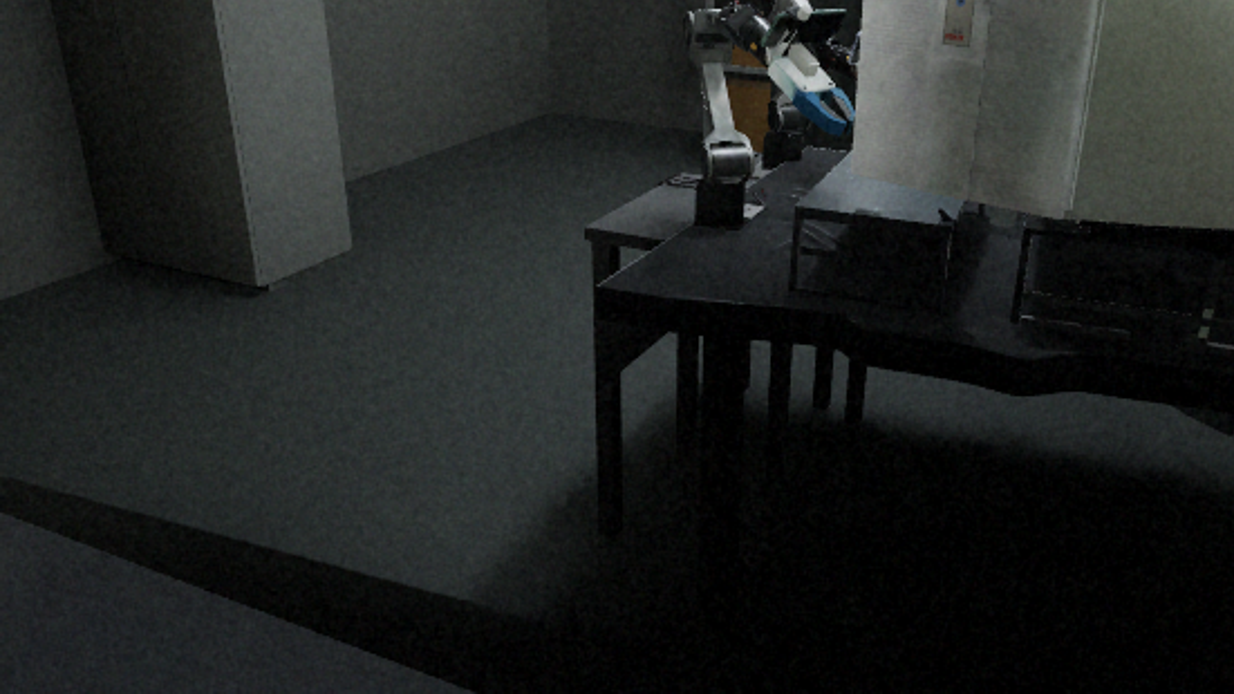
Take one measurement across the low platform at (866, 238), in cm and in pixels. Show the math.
Actual size ~ 25.6 cm
Opposite edges: (795, 210), (947, 271)
Apparent size = sqrt((947 - 795)**2 + (271 - 210)**2) = 164 px
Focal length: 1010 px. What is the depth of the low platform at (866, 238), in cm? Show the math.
Distance from the camera = focal length * actual size / apparent size = 1010 * 25.6 / 164 = 157.7 cm
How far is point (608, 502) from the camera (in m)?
2.210
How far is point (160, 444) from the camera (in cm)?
255.4
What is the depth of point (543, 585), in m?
2.082
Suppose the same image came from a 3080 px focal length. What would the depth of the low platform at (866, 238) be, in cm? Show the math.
Distance from the camera = focal length * actual size / apparent size = 3080 * 25.6 / 164 = 480.8 cm
